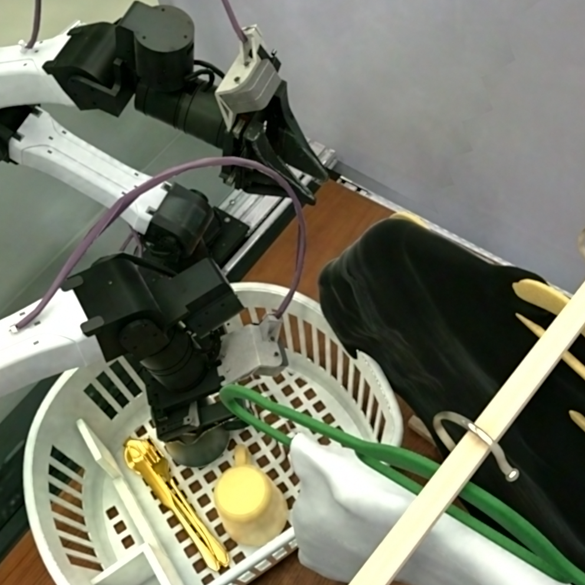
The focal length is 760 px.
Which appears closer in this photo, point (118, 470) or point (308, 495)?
point (308, 495)

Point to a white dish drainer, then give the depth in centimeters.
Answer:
(74, 430), 92.0 centimeters

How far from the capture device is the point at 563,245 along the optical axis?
1032 mm

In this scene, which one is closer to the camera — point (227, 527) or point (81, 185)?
point (227, 527)

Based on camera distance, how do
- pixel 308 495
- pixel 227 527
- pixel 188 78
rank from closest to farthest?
pixel 308 495, pixel 188 78, pixel 227 527

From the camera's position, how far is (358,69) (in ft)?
3.396

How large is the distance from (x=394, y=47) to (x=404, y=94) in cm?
7.3

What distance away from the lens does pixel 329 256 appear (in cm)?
112.3

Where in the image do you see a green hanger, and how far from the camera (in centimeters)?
(499,512), 41.1 centimeters

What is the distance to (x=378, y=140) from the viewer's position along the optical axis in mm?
1126

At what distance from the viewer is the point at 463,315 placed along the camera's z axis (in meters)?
0.579

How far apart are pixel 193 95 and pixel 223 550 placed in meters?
0.529

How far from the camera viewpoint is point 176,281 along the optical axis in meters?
0.743

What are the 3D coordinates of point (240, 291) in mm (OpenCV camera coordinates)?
(-63, -1, 923)

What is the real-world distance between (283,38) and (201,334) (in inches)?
20.65

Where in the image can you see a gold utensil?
(166, 497)

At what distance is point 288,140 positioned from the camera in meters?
0.798

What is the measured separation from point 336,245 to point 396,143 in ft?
0.559

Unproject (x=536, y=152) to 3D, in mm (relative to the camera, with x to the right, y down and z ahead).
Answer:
(300, -172, 933)

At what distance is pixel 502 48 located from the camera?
0.849m
